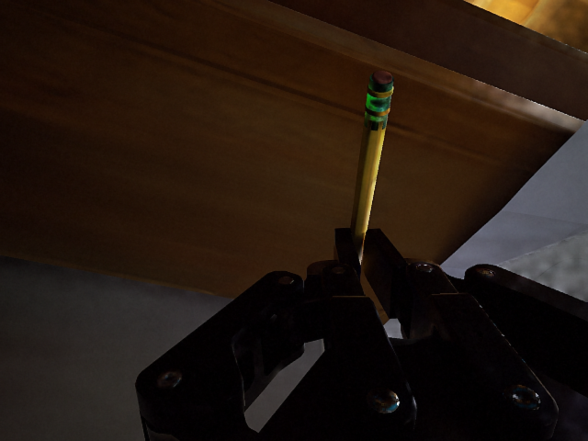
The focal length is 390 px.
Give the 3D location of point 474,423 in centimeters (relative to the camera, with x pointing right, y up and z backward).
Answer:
(3.4, -3.9, -7.4)

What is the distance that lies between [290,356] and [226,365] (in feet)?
0.131

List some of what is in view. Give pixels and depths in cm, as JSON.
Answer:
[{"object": "yellow pencil", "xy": [363, 186], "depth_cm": 13.9}]

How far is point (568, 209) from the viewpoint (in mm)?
214

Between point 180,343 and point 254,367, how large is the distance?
23 mm

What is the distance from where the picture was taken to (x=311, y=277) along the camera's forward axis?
5.22 inches

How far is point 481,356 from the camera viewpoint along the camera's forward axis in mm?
82

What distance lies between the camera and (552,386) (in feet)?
0.269

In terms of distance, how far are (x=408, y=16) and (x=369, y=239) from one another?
0.408 ft

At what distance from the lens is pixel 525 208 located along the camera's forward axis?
0.215 m

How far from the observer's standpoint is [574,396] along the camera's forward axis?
0.080m

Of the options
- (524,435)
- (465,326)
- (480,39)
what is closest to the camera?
(524,435)

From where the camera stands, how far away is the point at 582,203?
0.211 meters

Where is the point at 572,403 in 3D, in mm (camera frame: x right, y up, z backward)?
(56, -37, -78)

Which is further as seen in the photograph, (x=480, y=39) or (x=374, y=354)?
(x=480, y=39)

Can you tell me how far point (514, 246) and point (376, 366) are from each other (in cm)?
21.0

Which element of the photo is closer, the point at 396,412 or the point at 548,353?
the point at 396,412

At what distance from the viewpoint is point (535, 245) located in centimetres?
24.6
